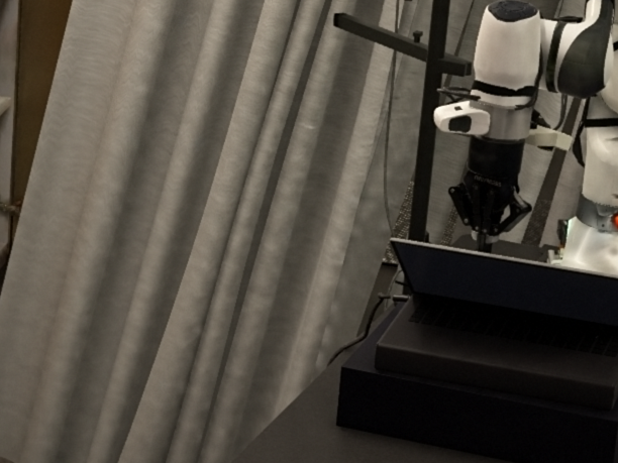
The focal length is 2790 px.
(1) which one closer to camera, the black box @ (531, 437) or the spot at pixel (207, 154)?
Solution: The black box @ (531, 437).
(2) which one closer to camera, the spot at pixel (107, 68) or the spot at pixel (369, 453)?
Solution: The spot at pixel (369, 453).
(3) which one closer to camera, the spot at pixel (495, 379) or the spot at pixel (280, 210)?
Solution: The spot at pixel (495, 379).
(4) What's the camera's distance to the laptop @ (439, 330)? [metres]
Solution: 3.96 m.
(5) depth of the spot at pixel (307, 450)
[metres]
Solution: 3.86 m.
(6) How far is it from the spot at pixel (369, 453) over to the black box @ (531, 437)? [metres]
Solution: 0.23 m.
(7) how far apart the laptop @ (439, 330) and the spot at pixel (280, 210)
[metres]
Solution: 1.05 m.
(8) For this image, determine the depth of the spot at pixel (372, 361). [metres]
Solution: 3.94 m.
